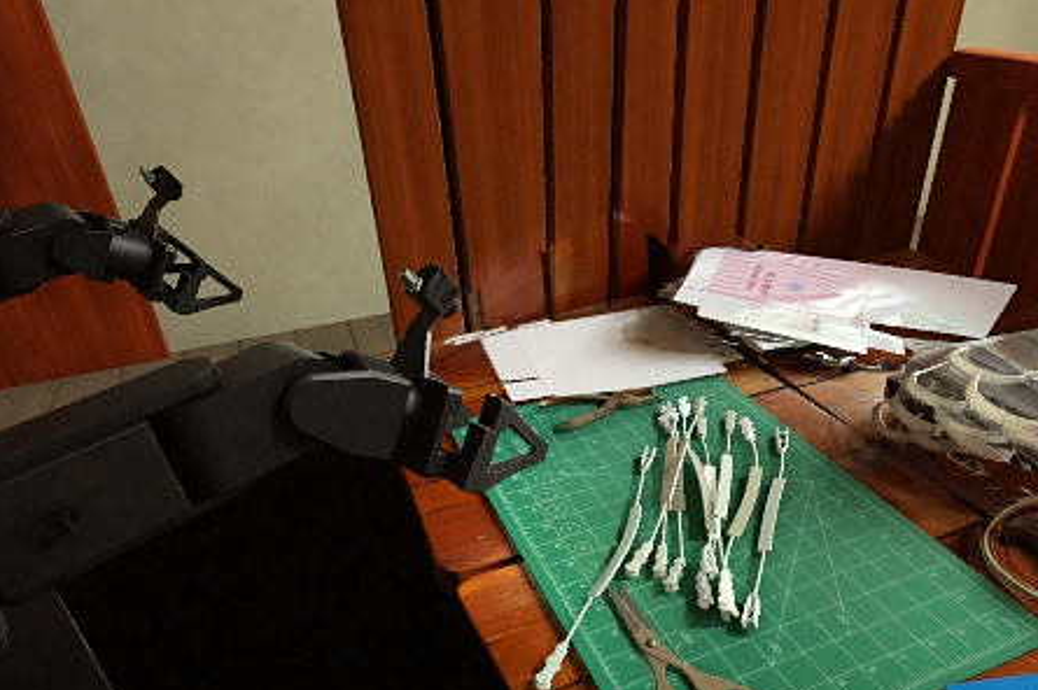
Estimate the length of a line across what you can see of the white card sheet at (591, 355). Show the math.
Actual size ≈ 26.3 cm
Endpoints: (497, 371), (714, 335)
Size in pixels = √((714 − 497)² + (371 − 335)²) = 220 px
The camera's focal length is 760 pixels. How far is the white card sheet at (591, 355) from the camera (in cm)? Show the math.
Distance = focal length × actual size / size in pixels = 760 × 26.3 / 220 = 90.9 cm
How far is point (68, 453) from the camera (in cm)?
39.1
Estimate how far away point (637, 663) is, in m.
0.51
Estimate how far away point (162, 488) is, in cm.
42.5
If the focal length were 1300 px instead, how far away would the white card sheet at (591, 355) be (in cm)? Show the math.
Distance = focal length × actual size / size in pixels = 1300 × 26.3 / 220 = 155.4 cm
